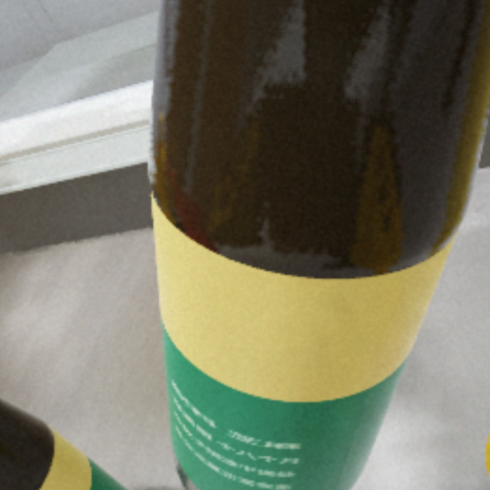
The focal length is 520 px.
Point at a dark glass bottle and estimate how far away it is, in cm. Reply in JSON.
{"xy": [260, 210], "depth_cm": 7.5}
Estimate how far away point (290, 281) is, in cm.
8.2
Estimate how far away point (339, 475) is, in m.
0.130
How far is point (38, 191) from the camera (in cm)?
56.9
